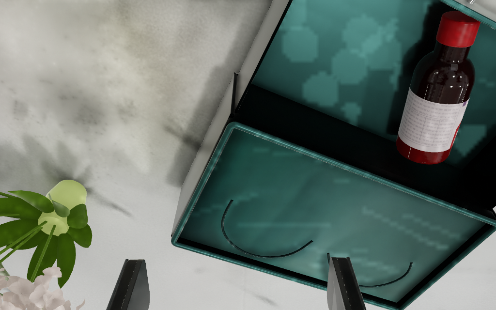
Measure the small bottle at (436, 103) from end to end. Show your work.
Physical size ≈ 9.5 cm
Edges: (421, 163), (452, 47)
Size in the image = √((452 - 421)² + (163 - 47)²) = 120 px
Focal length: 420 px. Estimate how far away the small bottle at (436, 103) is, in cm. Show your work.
Depth = focal length × physical size / size in the image = 420 × 9.5 / 120 = 33.2 cm
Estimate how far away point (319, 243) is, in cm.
36.8
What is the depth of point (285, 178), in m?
0.324
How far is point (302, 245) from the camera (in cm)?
36.9
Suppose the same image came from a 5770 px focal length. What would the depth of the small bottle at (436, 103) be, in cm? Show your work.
Depth = focal length × physical size / size in the image = 5770 × 9.5 / 120 = 456.8 cm
